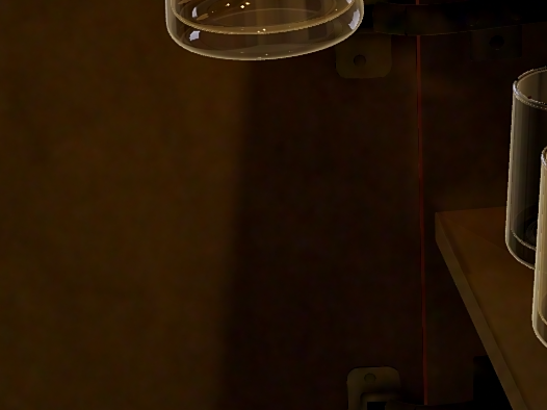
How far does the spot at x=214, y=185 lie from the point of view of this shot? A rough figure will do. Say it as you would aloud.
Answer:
forty-two inches
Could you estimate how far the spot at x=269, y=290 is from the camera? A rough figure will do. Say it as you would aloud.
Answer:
forty-three inches
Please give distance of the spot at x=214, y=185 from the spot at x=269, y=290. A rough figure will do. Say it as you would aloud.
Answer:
three inches
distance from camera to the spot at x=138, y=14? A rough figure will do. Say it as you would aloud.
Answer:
forty-one inches
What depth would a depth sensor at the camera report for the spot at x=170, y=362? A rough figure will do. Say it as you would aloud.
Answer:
forty-four inches
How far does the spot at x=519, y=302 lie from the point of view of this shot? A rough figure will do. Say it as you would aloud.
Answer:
thirty-eight inches
